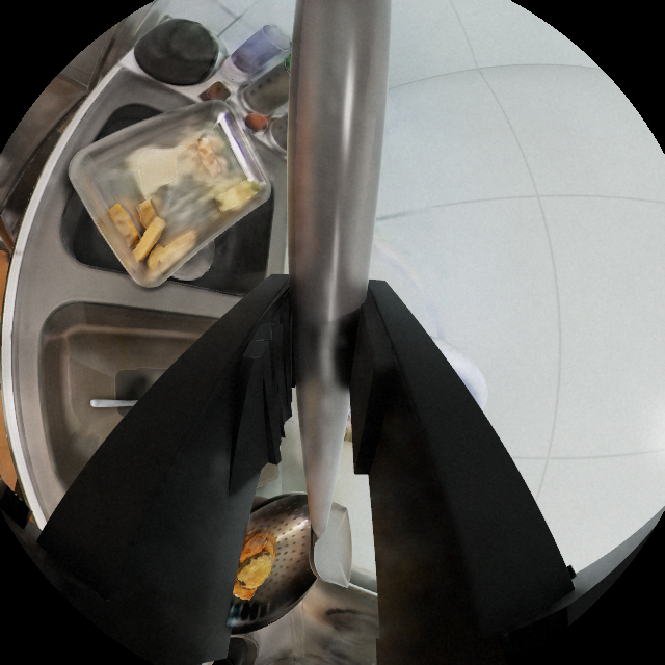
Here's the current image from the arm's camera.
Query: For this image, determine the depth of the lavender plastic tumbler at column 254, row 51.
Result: 29.5 cm
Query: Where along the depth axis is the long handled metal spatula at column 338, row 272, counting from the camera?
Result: 4.8 cm
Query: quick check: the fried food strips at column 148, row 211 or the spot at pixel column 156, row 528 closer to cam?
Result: the spot at pixel column 156, row 528
